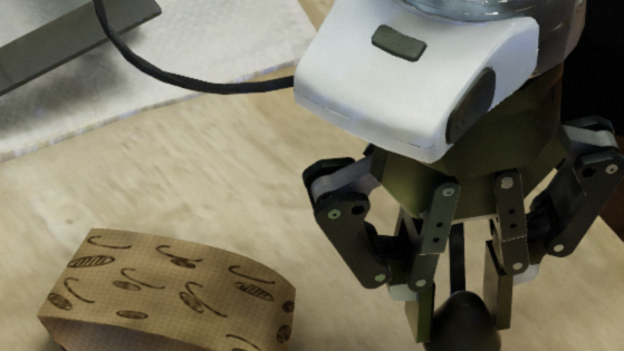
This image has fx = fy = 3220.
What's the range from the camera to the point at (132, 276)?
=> roughly 1.46 meters
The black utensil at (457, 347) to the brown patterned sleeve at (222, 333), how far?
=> roughly 0.12 meters
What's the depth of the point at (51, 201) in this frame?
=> roughly 1.56 meters
